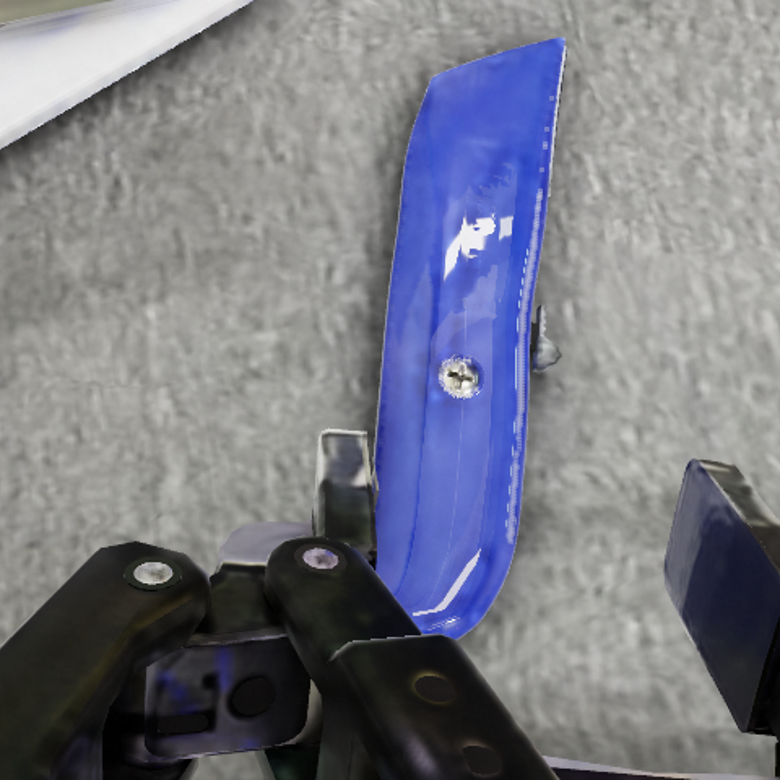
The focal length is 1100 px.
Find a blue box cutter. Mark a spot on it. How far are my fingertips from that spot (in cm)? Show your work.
Where the fingertips would meet: at (520, 498), depth: about 17.3 cm
Blue box cutter: at (426, 462), depth: about 22.5 cm
Forward = object depth - fingertip depth = 22.5 - 17.3 = 5.2 cm
Right of the fingertips: about -0.8 cm
Down from the fingertips: about -0.2 cm
Total distance = sqrt(forward^2 + right^2 + down^2) = sqrt(5.2^2 + (-0.8)^2 + (-0.2)^2) = 5.3 cm
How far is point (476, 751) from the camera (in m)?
0.089
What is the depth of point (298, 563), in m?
0.122
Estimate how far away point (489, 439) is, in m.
0.226
